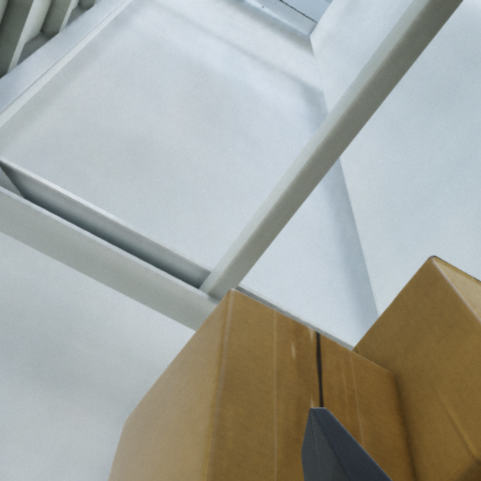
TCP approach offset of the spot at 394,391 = 5 inches
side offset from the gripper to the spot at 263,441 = 2 inches to the right
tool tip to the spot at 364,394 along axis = 5 inches
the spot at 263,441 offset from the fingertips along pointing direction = 3 inches
